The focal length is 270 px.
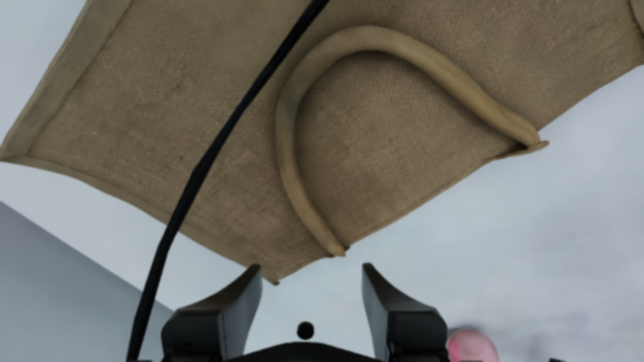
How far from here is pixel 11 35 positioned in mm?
222

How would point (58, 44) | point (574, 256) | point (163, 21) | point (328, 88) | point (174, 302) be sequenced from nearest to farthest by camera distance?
1. point (163, 21)
2. point (328, 88)
3. point (58, 44)
4. point (574, 256)
5. point (174, 302)

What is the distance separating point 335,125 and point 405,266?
0.692ft

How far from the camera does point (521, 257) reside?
0.31 m

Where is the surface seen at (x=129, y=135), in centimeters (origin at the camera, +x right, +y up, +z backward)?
(-14.3, 3.4, -20.2)

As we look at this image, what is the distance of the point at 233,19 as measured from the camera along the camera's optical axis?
16.9 cm

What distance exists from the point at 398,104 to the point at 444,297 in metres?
0.28

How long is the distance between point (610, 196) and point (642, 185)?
1.03 inches

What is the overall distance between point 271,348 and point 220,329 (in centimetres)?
3.1

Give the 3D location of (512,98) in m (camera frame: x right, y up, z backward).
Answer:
(0.134, 0.058, -0.192)

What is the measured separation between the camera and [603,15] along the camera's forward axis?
171 mm

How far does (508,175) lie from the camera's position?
10.34 inches

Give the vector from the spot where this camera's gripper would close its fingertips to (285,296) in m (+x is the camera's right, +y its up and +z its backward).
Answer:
(-0.043, -0.090, -0.186)

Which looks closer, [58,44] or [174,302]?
[58,44]

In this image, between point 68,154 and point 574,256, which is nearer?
point 68,154

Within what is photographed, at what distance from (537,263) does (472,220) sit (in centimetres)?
10.9

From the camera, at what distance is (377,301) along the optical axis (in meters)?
0.14

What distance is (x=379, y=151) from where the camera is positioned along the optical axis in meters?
0.21

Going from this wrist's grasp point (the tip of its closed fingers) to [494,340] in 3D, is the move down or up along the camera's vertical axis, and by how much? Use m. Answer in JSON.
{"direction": "down", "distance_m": 0.166}

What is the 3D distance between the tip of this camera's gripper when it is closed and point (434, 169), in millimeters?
125

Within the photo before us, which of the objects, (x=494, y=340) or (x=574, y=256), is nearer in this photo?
(x=574, y=256)

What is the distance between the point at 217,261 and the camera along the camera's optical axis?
344 millimetres

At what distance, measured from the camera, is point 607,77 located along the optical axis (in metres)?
0.19

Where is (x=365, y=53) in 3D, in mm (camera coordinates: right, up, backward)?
(30, 86, -184)

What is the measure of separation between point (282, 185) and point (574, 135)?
26.1 centimetres

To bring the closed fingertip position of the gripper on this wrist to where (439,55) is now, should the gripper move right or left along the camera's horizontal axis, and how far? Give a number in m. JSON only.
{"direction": "right", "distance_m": 0.080}

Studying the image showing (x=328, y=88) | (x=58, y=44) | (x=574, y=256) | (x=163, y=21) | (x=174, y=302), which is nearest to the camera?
(x=163, y=21)
